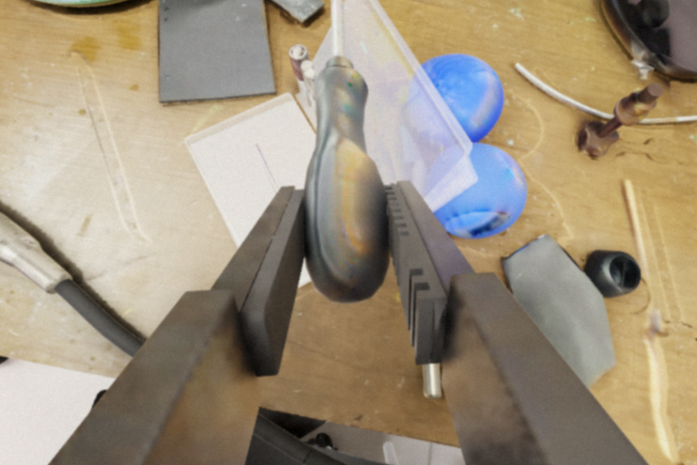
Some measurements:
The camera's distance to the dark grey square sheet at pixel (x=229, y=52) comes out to 20 centimeters.
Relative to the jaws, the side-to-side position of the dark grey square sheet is 6 centimeters to the left.
